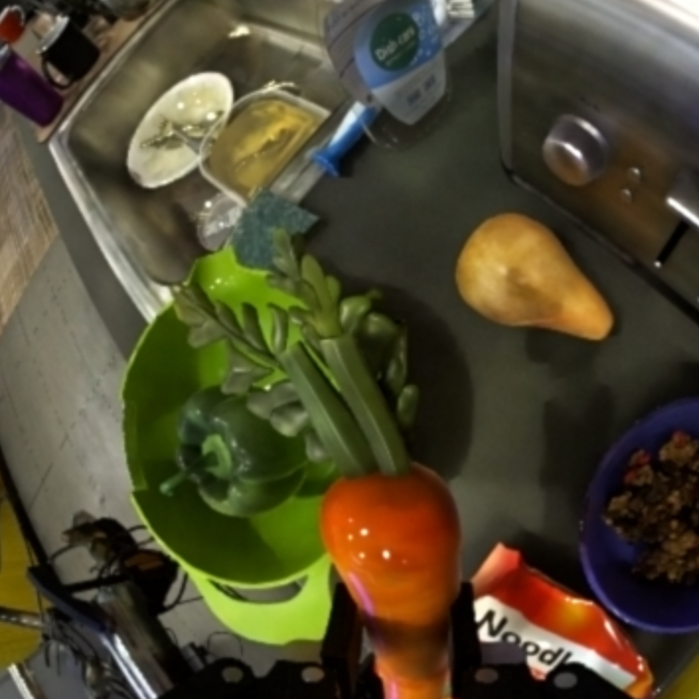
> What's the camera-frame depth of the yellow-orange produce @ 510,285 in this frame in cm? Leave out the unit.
24.2
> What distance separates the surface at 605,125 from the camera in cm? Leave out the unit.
16.8
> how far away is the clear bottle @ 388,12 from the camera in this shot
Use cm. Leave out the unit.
22.7
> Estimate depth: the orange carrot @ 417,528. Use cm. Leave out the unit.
11.0
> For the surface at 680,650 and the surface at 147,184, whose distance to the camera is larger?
surface at 147,184
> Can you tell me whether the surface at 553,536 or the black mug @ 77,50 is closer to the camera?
surface at 553,536
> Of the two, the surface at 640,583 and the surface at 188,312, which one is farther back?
surface at 640,583
